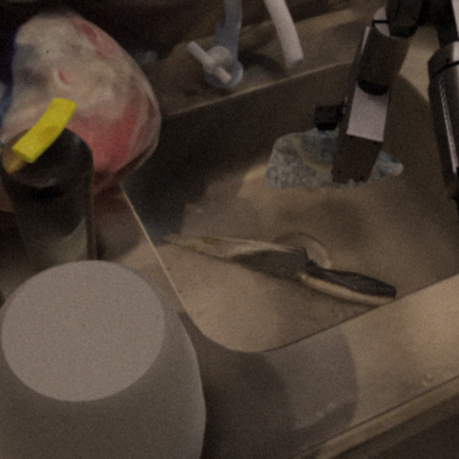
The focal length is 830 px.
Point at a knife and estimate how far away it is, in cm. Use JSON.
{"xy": [252, 250], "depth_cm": 112.7}
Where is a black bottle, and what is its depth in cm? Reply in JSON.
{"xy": [34, 157], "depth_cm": 73.9}
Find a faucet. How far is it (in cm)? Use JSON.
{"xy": [222, 69], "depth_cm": 101.9}
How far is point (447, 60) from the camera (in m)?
0.778
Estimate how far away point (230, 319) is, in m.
1.067
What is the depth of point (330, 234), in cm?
116.6
